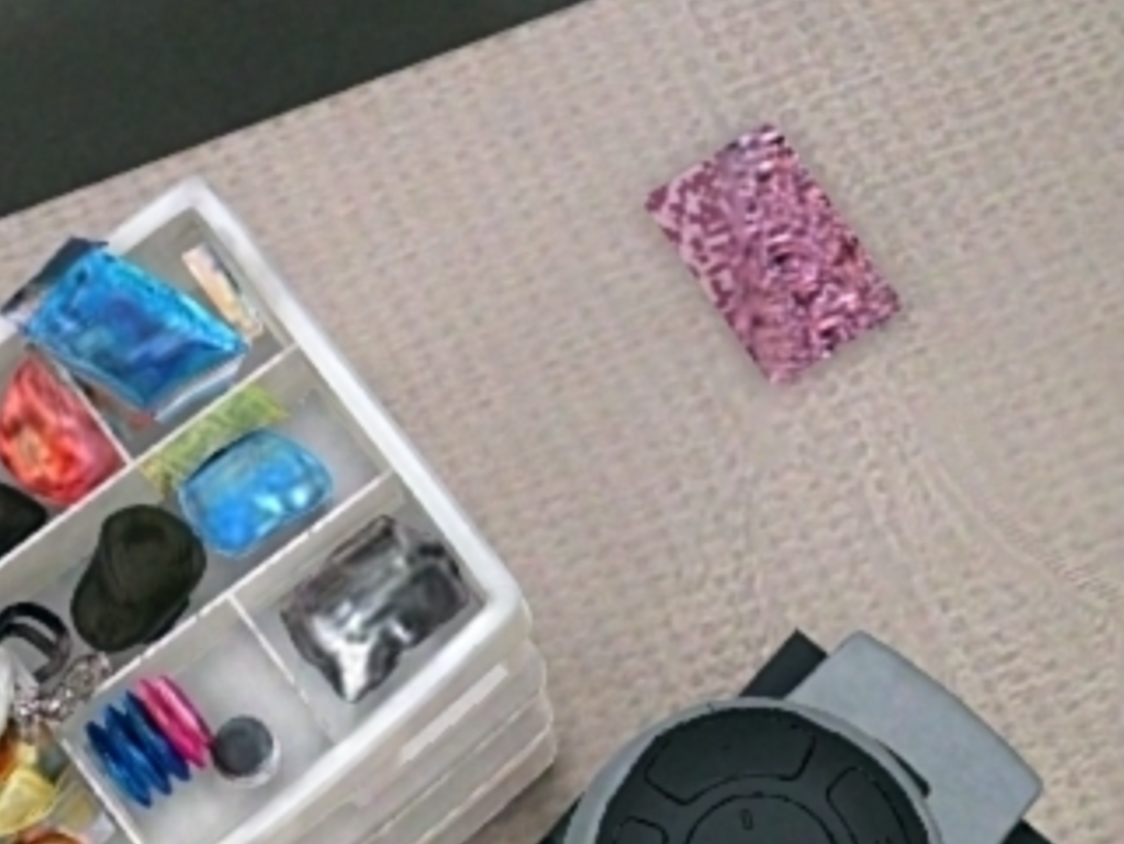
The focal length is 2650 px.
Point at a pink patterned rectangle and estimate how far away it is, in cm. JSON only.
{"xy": [726, 229], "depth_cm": 97.6}
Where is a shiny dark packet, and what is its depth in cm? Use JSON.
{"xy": [390, 576], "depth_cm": 74.2}
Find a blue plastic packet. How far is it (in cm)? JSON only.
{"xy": [159, 341], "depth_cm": 73.2}
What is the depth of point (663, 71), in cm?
100.4
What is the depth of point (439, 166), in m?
1.001
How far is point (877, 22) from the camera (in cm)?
100.2
